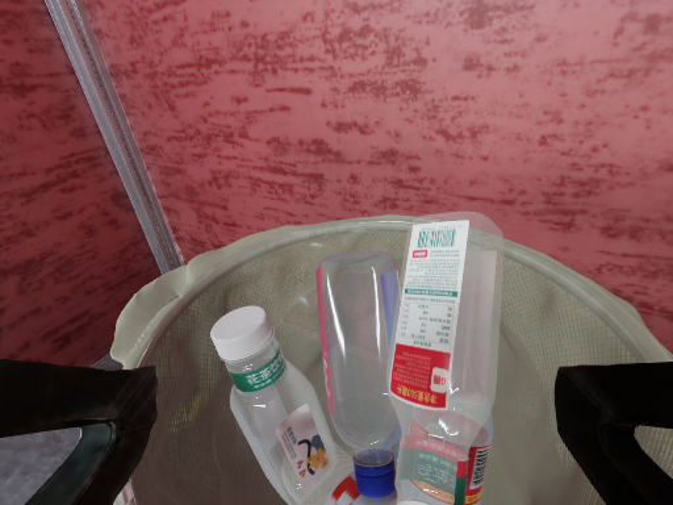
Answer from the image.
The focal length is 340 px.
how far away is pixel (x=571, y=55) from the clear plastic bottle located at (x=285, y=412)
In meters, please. Around 0.339 meters, point to point.
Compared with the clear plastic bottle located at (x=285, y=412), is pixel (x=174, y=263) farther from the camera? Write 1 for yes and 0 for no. 1
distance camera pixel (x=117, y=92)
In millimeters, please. Its depth is about 545 millimeters.
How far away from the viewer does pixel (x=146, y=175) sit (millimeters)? 610 millimeters or so.
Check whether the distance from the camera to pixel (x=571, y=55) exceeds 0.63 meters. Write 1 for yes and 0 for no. 0
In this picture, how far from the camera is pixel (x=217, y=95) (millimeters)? 441 millimeters from the camera.
